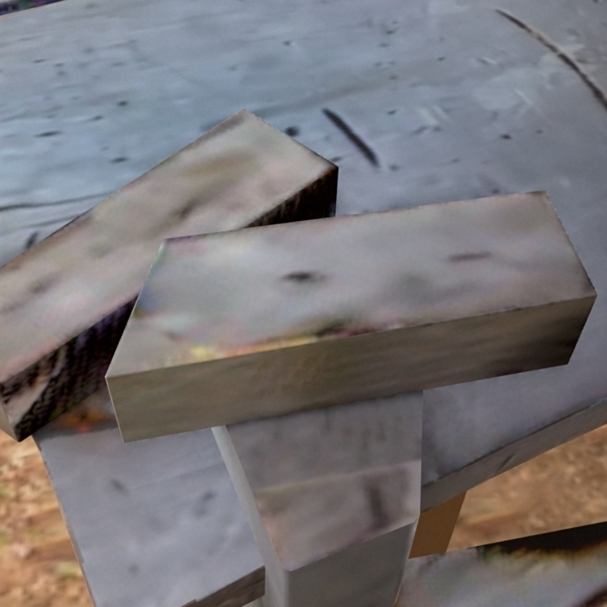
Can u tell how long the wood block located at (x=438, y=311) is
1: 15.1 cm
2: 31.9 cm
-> 1
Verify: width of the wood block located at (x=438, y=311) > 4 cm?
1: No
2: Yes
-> 2
